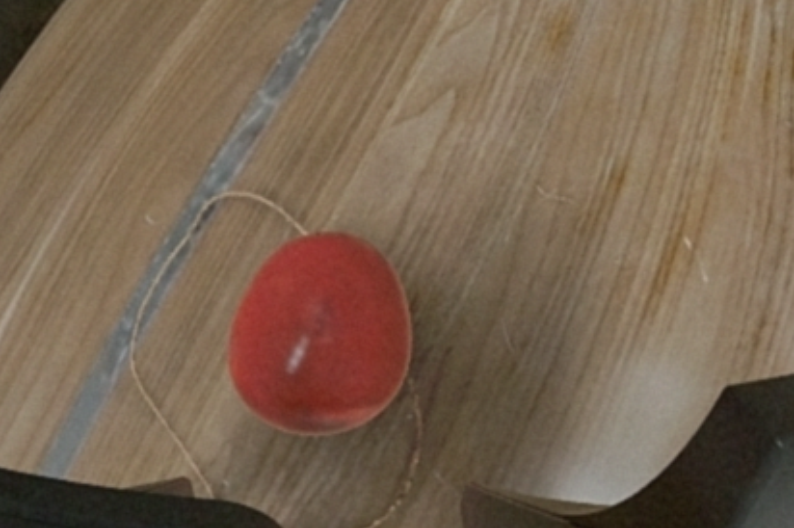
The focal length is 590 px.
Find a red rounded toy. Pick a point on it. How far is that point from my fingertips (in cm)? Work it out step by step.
Where the fingertips would meet: at (327, 497), depth ≈ 14.4 cm
Red rounded toy: at (317, 361), depth ≈ 20.3 cm
Forward = object depth - fingertip depth = 20.3 - 14.4 = 5.9 cm
Right of the fingertips ≈ -0.5 cm
Down from the fingertips ≈ -2.2 cm
Distance = √(forward² + right² + down²) = √(5.9² + (-0.5)² + (-2.2)²) = 6.3 cm
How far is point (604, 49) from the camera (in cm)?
29.5
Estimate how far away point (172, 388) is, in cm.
28.7
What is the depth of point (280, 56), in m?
0.357
